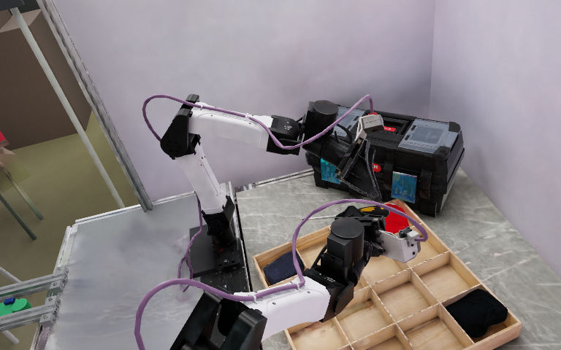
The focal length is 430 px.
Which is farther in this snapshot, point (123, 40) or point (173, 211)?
point (173, 211)

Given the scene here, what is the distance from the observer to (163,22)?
115.0 centimetres

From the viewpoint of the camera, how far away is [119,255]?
1.300m

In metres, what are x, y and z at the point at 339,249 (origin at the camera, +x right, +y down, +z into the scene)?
(0.097, 0.123, 0.706)

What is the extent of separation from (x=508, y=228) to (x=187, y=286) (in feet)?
2.763

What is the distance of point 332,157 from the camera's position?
3.052ft

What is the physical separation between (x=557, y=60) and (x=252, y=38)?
75.0 cm

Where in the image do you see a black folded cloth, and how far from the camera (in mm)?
(480, 305), 922 mm

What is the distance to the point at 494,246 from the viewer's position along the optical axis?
109.0cm

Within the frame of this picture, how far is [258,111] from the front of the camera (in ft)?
4.485

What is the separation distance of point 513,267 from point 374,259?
327mm

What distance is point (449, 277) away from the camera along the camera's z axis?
3.406 ft

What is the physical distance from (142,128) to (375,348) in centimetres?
89.9

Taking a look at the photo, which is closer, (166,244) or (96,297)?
(96,297)

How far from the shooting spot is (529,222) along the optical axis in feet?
3.453

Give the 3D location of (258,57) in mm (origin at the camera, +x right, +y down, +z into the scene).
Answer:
(-65, -346, 1261)

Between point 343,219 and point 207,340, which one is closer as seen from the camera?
point 207,340

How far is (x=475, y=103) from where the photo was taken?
45.83 inches
